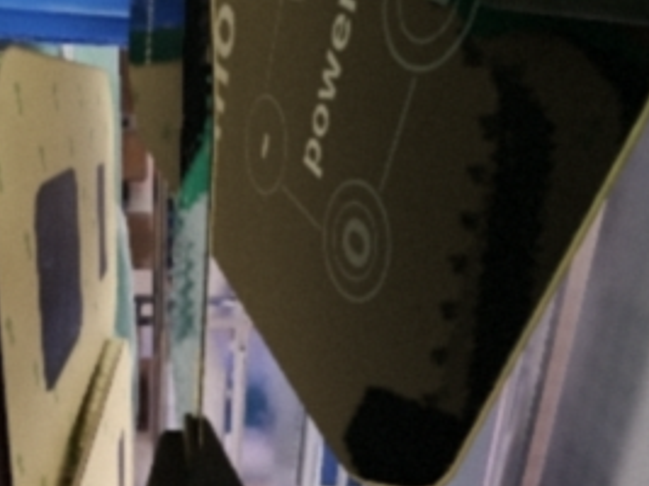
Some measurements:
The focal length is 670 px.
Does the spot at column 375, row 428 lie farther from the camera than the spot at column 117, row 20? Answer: no
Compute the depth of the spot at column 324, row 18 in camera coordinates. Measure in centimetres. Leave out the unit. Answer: 9.2
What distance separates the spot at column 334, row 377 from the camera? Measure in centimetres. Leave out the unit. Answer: 9.5
